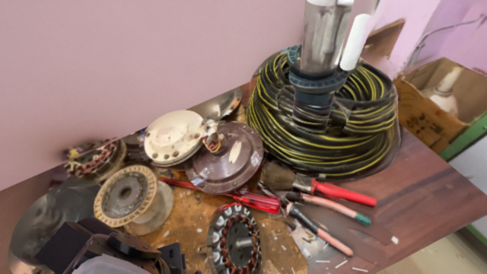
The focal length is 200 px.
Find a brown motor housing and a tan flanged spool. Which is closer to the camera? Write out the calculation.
Brown motor housing: pixel (231, 144), depth: about 44.4 cm
Tan flanged spool: pixel (135, 198), depth: about 38.6 cm
Compare the depths: 38.6 < 44.4
Closer: tan flanged spool
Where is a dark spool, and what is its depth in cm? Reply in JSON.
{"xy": [317, 92], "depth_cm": 35.5}
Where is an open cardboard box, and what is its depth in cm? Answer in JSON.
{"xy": [437, 105], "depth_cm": 78.8}
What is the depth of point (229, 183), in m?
0.410
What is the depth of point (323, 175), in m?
0.416
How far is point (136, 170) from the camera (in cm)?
42.5
